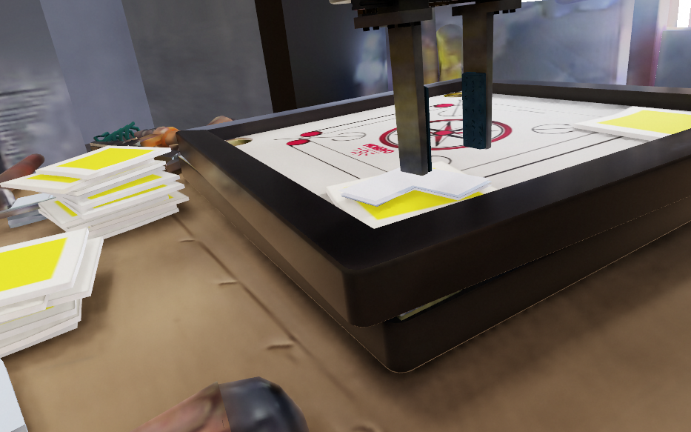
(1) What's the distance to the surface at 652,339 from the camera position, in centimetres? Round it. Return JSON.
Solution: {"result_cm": 25}
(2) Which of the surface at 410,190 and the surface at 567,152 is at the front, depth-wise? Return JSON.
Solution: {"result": "surface at 410,190"}
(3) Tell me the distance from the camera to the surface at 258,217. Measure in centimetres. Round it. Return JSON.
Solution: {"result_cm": 33}
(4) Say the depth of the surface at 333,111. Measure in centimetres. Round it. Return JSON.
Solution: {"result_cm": 68}
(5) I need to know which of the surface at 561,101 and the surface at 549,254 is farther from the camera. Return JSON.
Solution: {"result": "surface at 561,101"}
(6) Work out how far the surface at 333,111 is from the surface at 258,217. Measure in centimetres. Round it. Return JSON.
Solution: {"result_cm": 38}
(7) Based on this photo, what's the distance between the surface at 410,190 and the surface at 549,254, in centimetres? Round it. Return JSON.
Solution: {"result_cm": 10}
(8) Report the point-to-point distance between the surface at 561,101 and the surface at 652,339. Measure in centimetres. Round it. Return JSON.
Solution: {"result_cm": 44}
